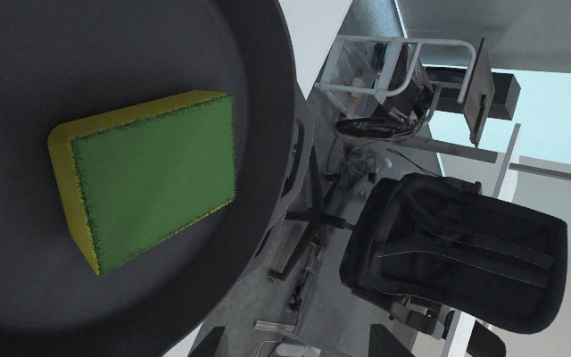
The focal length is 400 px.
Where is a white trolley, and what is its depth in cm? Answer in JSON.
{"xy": [348, 71], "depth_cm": 197.6}
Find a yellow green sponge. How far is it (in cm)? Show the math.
Position in the image: (164, 191)
Endpoints: (62, 205), (236, 161)
Size in the image = √((236 − 62)² + (205 − 161)²) = 179 px
Physical size ≈ 9.3 cm
Distance from the camera = focal length × physical size / size in the image = 400 × 9.3 / 179 = 20.8 cm
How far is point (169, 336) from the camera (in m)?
0.233
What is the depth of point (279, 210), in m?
0.286
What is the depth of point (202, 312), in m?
0.250
